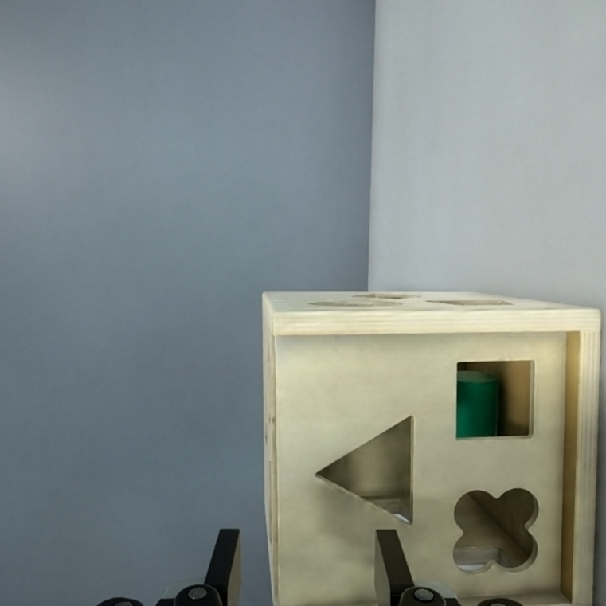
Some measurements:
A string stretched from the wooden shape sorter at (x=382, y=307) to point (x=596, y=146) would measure 12 cm.
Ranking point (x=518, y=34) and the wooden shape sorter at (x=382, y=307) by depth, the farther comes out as point (x=518, y=34).
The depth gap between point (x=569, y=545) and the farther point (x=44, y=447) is 46 cm.
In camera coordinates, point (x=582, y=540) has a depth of 26 cm.
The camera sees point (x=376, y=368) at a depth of 25 cm.
